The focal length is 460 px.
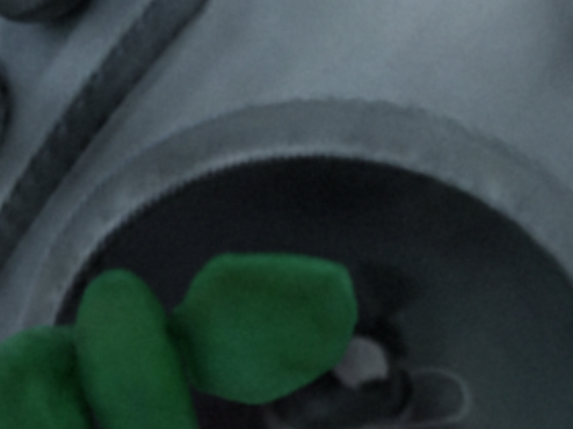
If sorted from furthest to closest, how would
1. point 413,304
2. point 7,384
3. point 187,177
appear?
point 413,304
point 187,177
point 7,384

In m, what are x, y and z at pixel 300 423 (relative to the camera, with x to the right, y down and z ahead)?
(0.007, 0.069, 0.143)

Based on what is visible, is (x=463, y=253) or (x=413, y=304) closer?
(x=463, y=253)

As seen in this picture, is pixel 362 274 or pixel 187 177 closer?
pixel 187 177

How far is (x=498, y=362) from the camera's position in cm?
10.9

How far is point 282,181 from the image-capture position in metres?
0.10

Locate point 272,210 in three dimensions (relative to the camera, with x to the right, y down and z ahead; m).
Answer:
(-0.003, -0.001, 0.110)

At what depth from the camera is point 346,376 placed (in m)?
0.14

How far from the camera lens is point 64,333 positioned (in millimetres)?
81

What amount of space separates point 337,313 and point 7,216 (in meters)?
0.08

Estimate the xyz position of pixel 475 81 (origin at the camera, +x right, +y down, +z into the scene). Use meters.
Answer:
(0.035, -0.025, 0.078)

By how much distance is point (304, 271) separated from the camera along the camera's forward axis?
0.239 ft

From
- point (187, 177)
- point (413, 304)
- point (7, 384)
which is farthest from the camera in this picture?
point (413, 304)

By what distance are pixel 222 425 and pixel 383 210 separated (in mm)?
91

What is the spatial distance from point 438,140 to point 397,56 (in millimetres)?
18

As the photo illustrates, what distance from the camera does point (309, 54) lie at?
87 millimetres

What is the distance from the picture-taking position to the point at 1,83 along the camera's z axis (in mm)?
90

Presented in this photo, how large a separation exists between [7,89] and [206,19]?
49mm

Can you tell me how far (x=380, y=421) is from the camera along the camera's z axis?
136mm

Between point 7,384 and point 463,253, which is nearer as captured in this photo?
point 7,384

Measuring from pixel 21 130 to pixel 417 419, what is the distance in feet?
0.44

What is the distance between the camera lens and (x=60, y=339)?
7.9cm
